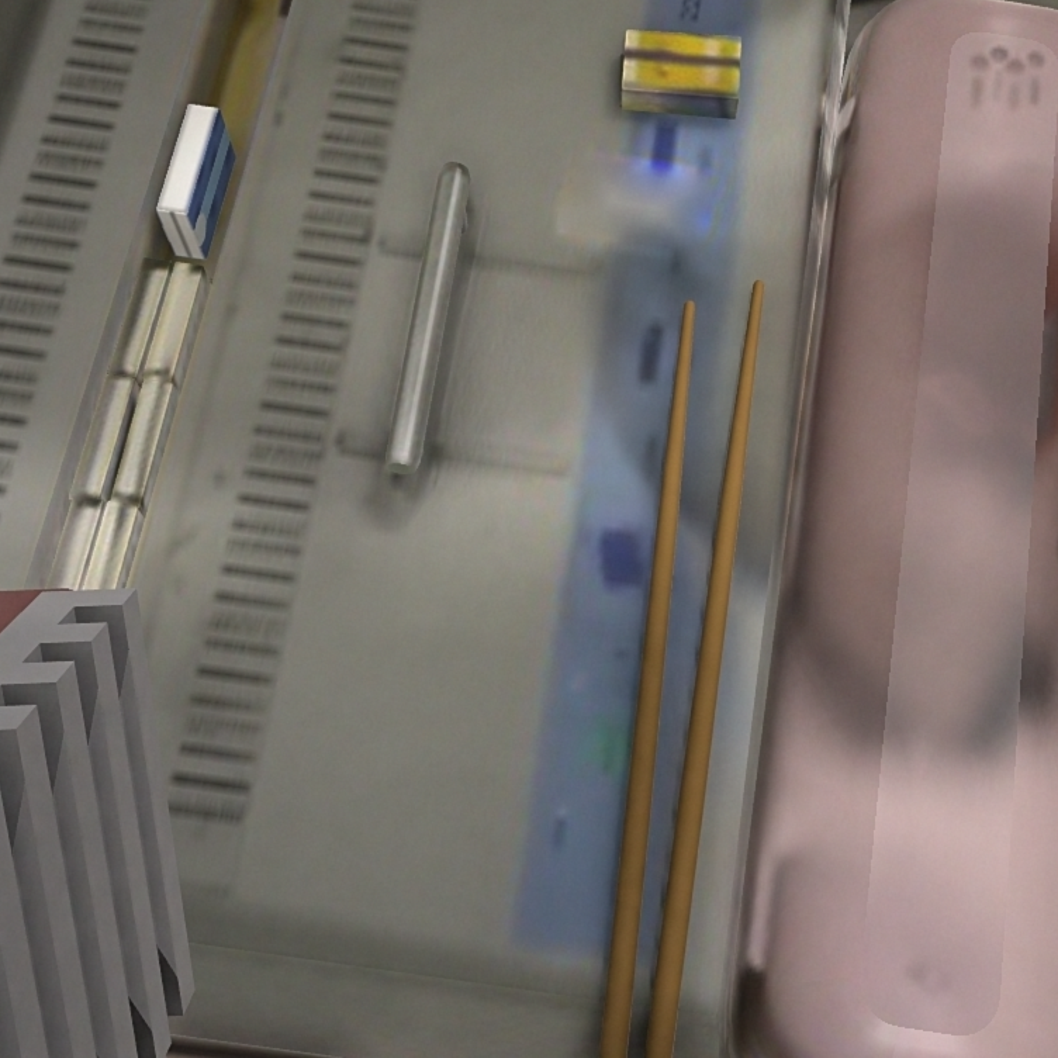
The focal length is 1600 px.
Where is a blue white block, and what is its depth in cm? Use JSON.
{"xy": [186, 210], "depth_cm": 45.9}
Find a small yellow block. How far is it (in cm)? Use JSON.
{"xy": [684, 66], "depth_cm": 47.4}
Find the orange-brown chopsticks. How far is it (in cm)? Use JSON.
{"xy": [702, 709], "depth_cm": 40.4}
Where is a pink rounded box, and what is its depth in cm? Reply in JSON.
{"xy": [964, 729], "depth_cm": 40.1}
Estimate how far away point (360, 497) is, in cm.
42.6
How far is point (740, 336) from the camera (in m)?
0.453
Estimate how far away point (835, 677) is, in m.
0.409
